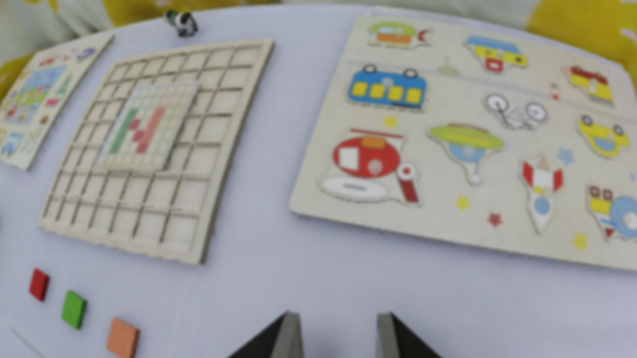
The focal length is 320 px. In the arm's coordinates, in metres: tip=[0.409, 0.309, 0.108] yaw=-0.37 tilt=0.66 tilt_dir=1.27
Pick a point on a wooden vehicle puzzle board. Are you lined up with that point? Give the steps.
Wooden vehicle puzzle board: pixel (461, 224)
Spot straight below the gripper: (345, 336)
Offset right in the image ~ 0.073 m
Offset up in the image ~ 0.066 m
Image right, in the arm's axes = (cos(yaw), sin(yaw)) = (cos(-0.37), sin(-0.37)) = (0.932, -0.362)
Image up, in the arm's axes = (-sin(yaw), cos(yaw)) = (0.362, 0.932)
Move = offset right * image right + offset up * image up = 0.073 * (0.932, -0.362) + 0.066 * (0.362, 0.932) = (0.092, 0.035) m
New position = tip + move = (0.409, 0.309) + (0.092, 0.035) = (0.501, 0.344) m
Length of the move = sqrt(0.092**2 + 0.035**2) = 0.098 m
Lined up (within 0.02 m)? 0.098 >= 0.02, so no
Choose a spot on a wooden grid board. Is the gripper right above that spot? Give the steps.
Wooden grid board: pixel (91, 203)
Spot straight below the gripper: (345, 336)
Offset right in the image ~ -0.227 m
Offset up in the image ~ 0.085 m
Image right, in the arm's axes = (cos(yaw), sin(yaw)) = (cos(-0.37), sin(-0.37)) = (0.932, -0.362)
Image up, in the arm's axes = (-sin(yaw), cos(yaw)) = (0.362, 0.932)
Move = offset right * image right + offset up * image up = -0.227 * (0.932, -0.362) + 0.085 * (0.362, 0.932) = (-0.181, 0.161) m
New position = tip + move = (0.409, 0.309) + (-0.181, 0.161) = (0.228, 0.470) m
Length of the move = sqrt((-0.181)**2 + 0.161**2) = 0.242 m
Lined up (within 0.02 m)? 0.242 >= 0.02, so no
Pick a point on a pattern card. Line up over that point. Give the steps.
Pattern card: pixel (135, 148)
Spot straight below the gripper: (345, 336)
Offset right in the image ~ -0.183 m
Offset up in the image ~ 0.135 m
Image right, in the arm's axes = (cos(yaw), sin(yaw)) = (cos(-0.37), sin(-0.37)) = (0.932, -0.362)
Image up, in the arm's axes = (-sin(yaw), cos(yaw)) = (0.362, 0.932)
Move = offset right * image right + offset up * image up = -0.183 * (0.932, -0.362) + 0.135 * (0.362, 0.932) = (-0.122, 0.192) m
New position = tip + move = (0.409, 0.309) + (-0.122, 0.192) = (0.287, 0.501) m
Length of the move = sqrt((-0.122)**2 + 0.192**2) = 0.227 m
Lined up already (within 0.02 m)? 0.227 >= 0.02, so no
